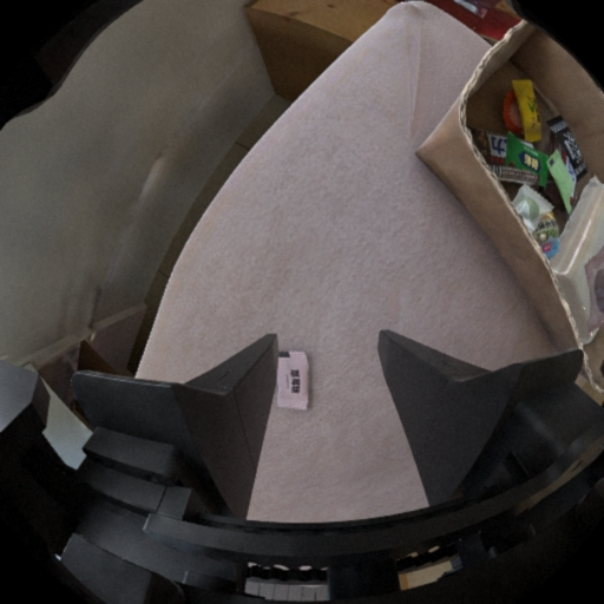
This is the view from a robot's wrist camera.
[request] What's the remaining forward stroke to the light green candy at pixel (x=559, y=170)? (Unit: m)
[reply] 0.029 m
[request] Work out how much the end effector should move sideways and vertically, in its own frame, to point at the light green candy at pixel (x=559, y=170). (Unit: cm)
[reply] right by 17.4 cm, then up by 11.0 cm
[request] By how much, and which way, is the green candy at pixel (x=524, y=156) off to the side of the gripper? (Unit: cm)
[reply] right by 13.2 cm
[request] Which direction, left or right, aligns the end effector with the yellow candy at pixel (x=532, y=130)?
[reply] right
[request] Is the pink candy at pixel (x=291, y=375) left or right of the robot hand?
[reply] left
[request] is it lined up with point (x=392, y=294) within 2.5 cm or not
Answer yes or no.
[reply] no
